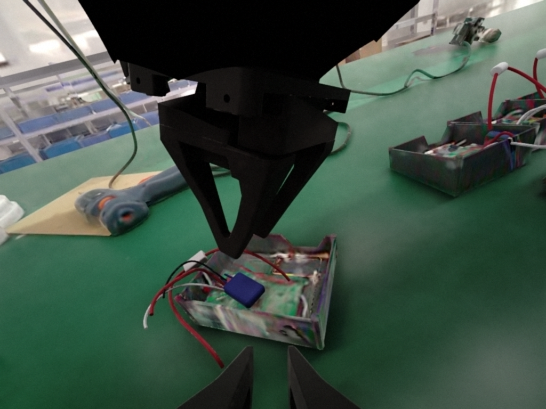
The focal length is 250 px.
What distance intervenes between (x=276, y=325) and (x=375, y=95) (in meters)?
0.57

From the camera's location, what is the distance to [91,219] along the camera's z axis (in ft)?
1.10

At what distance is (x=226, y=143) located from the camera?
10.2 centimetres

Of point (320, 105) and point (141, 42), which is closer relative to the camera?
point (141, 42)

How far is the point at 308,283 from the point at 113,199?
0.27 m

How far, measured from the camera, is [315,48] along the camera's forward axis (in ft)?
0.05

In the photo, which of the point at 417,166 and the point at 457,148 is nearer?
the point at 417,166

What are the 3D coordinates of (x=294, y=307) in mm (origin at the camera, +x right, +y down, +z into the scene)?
(13, 64, 157)

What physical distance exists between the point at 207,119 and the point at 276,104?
0.04 m

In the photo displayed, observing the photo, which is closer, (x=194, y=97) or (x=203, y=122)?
(x=203, y=122)

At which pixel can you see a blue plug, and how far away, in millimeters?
(241, 283), 173 millimeters

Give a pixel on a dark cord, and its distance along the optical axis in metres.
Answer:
[30, 4], 0.316 metres

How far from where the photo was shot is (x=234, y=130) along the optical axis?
0.10 meters

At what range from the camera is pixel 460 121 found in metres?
0.30

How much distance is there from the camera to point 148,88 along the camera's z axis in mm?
95

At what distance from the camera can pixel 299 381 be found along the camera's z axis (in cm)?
7.0

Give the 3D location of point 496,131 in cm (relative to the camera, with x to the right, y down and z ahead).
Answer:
(22.6, -7.4, 25.3)

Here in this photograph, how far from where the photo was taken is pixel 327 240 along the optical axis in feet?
0.62
